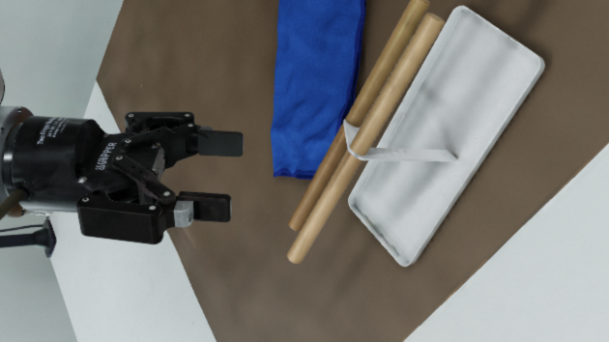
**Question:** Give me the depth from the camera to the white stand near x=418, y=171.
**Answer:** Seen from the camera, the white stand near x=418, y=171 lies at a depth of 0.61 metres.

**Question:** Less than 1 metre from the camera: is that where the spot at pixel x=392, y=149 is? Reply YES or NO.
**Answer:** YES

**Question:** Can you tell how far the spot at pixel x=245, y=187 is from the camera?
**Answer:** The spot at pixel x=245, y=187 appears at a camera distance of 0.83 metres.

